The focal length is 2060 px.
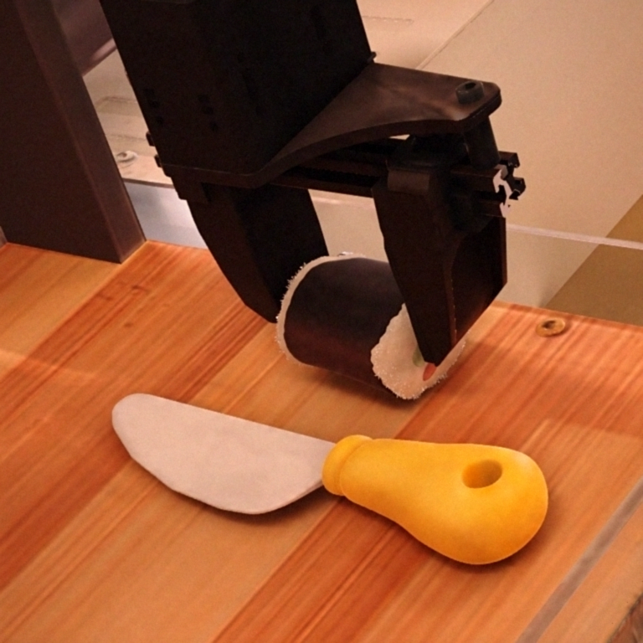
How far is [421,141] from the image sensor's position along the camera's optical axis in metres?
0.428

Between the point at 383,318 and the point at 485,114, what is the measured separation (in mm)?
65

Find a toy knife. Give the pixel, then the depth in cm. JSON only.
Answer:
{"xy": [449, 504], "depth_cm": 41.4}

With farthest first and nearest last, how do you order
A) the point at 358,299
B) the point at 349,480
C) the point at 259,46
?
the point at 358,299, the point at 349,480, the point at 259,46

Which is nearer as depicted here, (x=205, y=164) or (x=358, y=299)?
(x=205, y=164)

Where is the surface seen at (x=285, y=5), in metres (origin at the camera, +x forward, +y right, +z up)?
(0.416, -0.007, 0.064)

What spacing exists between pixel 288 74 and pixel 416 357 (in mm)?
78

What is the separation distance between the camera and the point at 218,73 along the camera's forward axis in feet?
1.327

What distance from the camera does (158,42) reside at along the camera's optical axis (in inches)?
16.06

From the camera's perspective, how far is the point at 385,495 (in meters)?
0.430

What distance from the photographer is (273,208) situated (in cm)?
47.6

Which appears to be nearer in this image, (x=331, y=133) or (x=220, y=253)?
(x=331, y=133)

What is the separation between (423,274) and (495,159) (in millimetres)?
31

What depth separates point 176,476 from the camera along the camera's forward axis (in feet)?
1.536

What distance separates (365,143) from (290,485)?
7.6cm

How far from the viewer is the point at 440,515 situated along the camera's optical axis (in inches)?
16.33

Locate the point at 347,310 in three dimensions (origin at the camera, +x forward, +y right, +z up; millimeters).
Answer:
(465, 6, 3)

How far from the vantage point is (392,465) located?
17.04 inches
